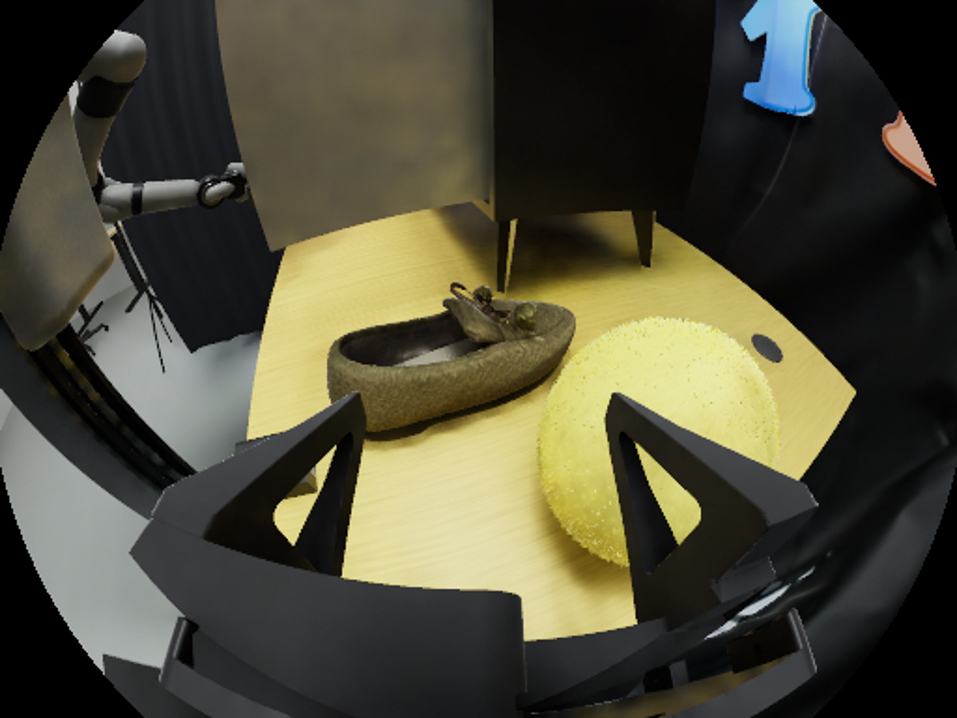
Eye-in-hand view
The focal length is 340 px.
1. Verify: TCP axis passes within 3 centimetres of the brown fuzzy shoe near (485, 367). Return a boolean.
false
2. Point (298, 201) vs point (802, 430), closer to tool tip?
point (298, 201)
3. How far is the brown fuzzy shoe near (485, 367) beyond where the jaws currently end, along the gripper axis? Answer in cm. Spell it out.
thirteen centimetres
4. Left/right offset of point (372, 539) with respect to the end effector? Answer in cm. Spell it out.
left: eight centimetres
5. fingertips to point (372, 539), forward component along the gripper's pointing direction only? Answer in cm. Spell it out.
two centimetres
